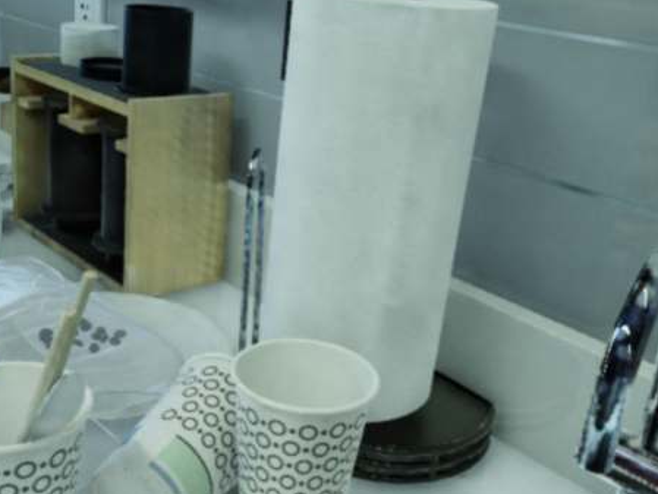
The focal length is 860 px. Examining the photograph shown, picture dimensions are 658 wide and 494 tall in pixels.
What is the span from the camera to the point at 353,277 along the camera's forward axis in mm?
570

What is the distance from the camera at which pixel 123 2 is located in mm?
1023

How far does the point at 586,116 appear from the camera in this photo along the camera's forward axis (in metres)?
0.609

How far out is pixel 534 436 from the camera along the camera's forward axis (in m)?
0.662

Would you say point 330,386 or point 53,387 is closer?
point 53,387

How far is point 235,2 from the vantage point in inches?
34.23

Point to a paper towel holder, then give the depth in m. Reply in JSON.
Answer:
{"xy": [430, 436], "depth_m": 0.632}

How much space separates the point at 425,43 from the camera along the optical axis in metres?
0.518

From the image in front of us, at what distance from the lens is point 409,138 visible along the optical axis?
1.765 ft

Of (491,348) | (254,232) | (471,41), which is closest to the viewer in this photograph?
(471,41)

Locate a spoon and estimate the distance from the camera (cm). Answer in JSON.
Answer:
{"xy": [54, 417], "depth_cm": 41.8}

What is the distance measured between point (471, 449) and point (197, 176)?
0.389 metres

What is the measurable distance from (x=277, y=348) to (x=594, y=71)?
0.941ft

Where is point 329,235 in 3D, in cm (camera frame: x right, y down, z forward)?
(0.0, -0.8, 56.5)

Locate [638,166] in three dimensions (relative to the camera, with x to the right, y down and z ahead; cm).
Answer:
(20.6, -5.4, 58.8)

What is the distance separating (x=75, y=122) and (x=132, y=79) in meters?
0.089

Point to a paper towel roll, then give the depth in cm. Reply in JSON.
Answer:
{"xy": [392, 150], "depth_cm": 53.9}

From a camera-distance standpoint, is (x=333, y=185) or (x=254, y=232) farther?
(x=254, y=232)

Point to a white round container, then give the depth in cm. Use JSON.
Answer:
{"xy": [76, 34], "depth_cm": 93.5}

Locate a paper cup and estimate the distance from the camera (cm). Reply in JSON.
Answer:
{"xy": [289, 450], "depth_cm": 48.8}

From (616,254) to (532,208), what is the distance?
72mm

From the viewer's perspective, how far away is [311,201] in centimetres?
56.5
